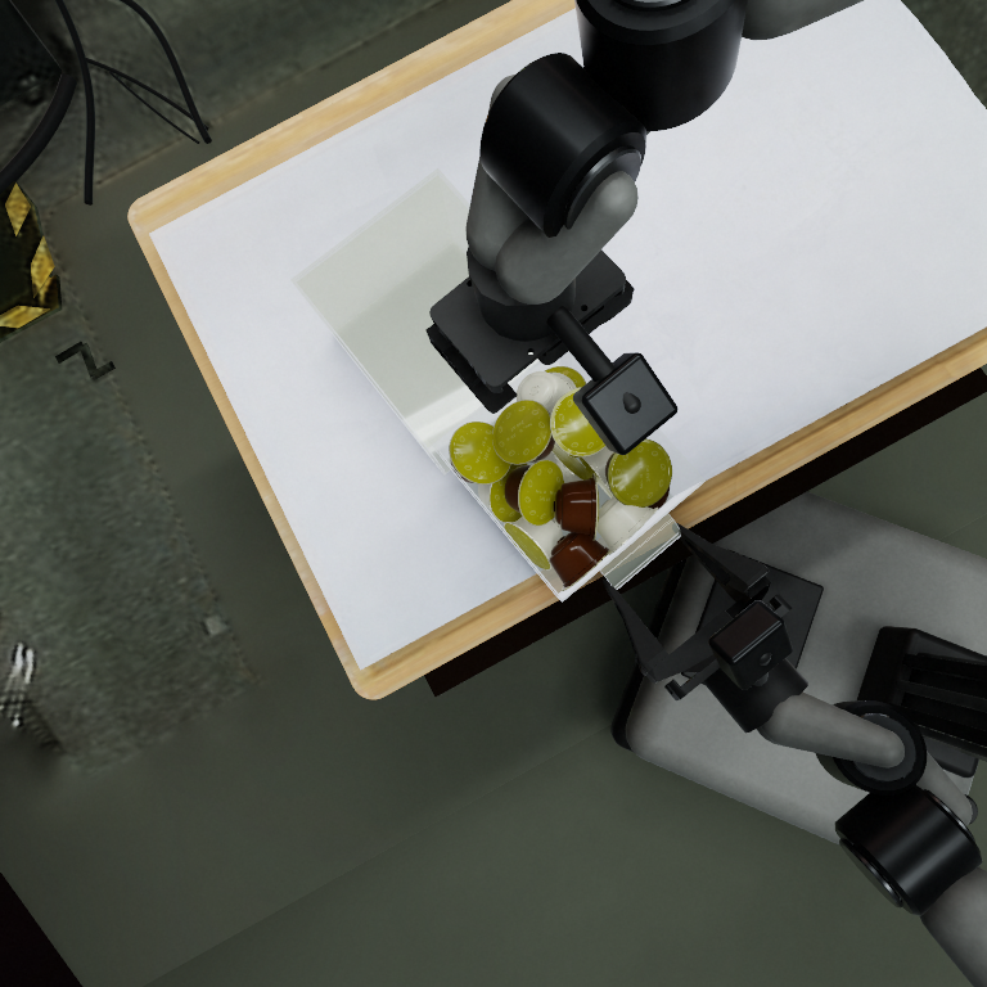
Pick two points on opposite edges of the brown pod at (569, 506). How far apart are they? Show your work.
Real span ~ 3.9 cm
Endpoints: (552, 506), (598, 506)
Apparent span = 598 - 552 = 46 px
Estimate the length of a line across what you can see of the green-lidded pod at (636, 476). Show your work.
Real span ~ 5.5 cm
Endpoints: (610, 488), (670, 462)
Apparent span = sqrt((670 - 610)**2 + (488 - 462)**2) = 65 px
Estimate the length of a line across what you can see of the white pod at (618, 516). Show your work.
Real span ~ 3.6 cm
Endpoints: (604, 502), (634, 533)
Apparent span = sqrt((634 - 604)**2 + (533 - 502)**2) = 43 px
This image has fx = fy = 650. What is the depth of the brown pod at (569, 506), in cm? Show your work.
Depth = focal length * real span / apparent span = 650 * 3.9 / 46 = 55.1 cm
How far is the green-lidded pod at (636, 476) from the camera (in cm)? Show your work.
Depth = focal length * real span / apparent span = 650 * 5.5 / 65 = 55.0 cm
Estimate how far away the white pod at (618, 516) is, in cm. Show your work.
Depth = focal length * real span / apparent span = 650 * 3.6 / 43 = 54.4 cm
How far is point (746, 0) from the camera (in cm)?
23.4
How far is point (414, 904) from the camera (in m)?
1.12
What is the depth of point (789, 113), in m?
0.65
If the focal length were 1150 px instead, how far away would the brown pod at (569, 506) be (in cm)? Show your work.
Depth = focal length * real span / apparent span = 1150 * 3.9 / 46 = 97.5 cm
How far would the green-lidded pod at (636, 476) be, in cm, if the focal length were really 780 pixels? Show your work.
Depth = focal length * real span / apparent span = 780 * 5.5 / 65 = 66.0 cm
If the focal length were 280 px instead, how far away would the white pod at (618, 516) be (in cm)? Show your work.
Depth = focal length * real span / apparent span = 280 * 3.6 / 43 = 23.4 cm
